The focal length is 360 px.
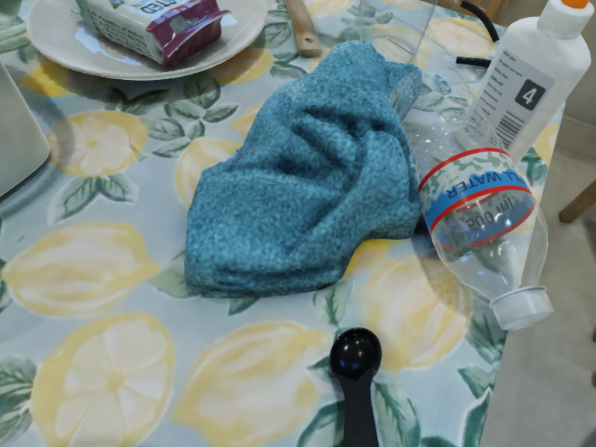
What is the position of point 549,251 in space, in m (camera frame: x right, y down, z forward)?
(0.823, 0.093, 1.094)

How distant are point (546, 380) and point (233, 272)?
103.3 cm

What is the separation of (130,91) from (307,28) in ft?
0.626

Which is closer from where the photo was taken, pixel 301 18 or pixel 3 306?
pixel 3 306

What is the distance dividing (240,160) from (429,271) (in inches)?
5.93

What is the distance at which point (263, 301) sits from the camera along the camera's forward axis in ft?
0.761

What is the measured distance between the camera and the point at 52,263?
0.823 feet

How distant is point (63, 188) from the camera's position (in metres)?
0.286

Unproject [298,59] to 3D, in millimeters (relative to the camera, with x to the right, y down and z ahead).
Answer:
(2, -170, 381)

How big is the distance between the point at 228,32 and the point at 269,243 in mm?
285

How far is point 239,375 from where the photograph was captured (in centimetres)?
20.7

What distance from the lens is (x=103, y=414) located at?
0.652ft

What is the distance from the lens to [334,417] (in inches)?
7.59

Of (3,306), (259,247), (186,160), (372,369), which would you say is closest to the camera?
(372,369)

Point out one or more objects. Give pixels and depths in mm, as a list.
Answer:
- clear container [397,22]: 330 mm
- blue cloth [301,143]: 241 mm
- clear plastic bottle [469,232]: 196 mm

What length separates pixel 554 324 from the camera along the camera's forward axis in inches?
37.70

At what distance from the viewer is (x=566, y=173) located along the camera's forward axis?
1.285 metres

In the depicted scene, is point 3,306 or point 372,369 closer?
point 372,369
